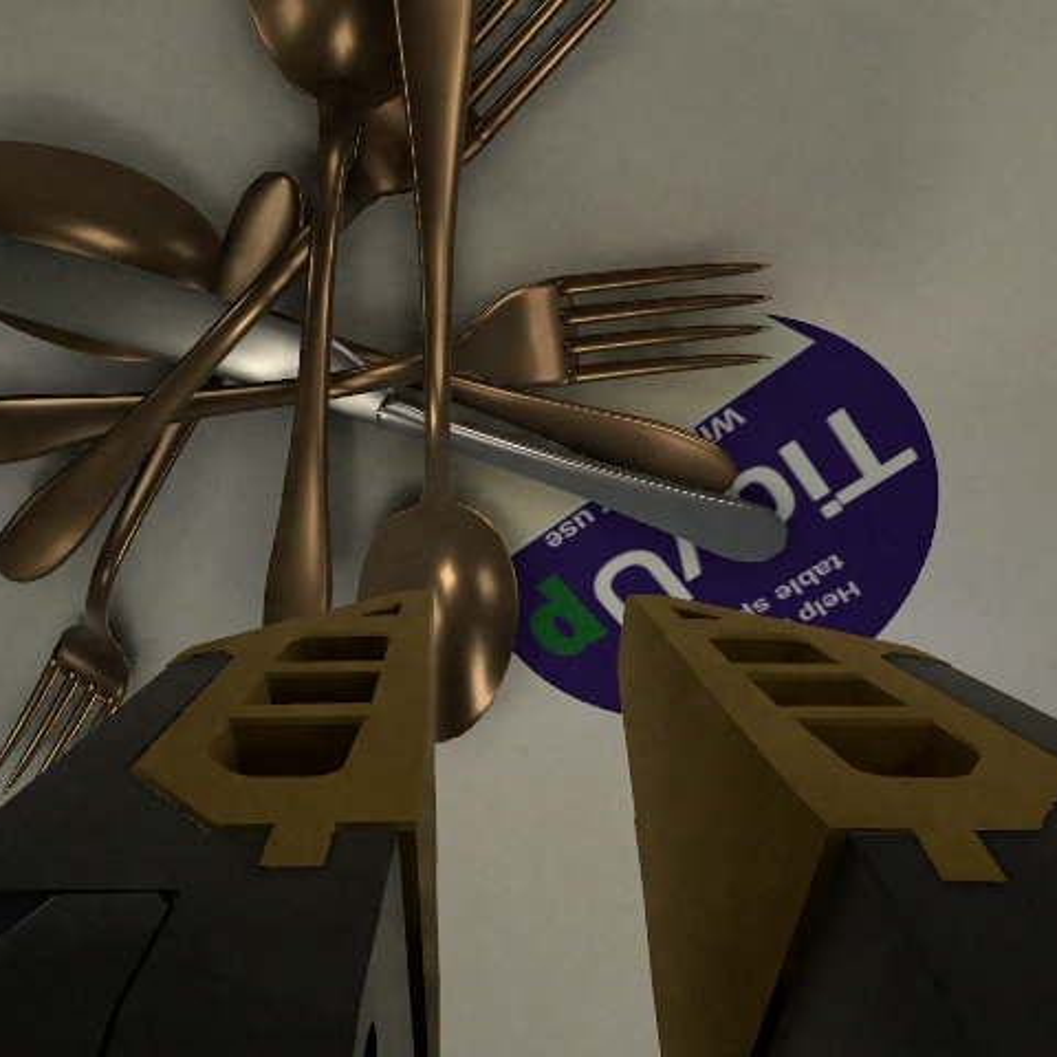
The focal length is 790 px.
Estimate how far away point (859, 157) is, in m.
0.171
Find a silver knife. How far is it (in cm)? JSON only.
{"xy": [84, 293], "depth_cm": 17.0}
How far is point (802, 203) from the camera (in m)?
0.176
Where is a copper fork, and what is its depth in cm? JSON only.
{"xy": [503, 342], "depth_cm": 18.7}
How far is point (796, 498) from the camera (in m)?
0.208
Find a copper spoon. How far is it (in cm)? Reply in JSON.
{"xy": [463, 633], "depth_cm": 22.5}
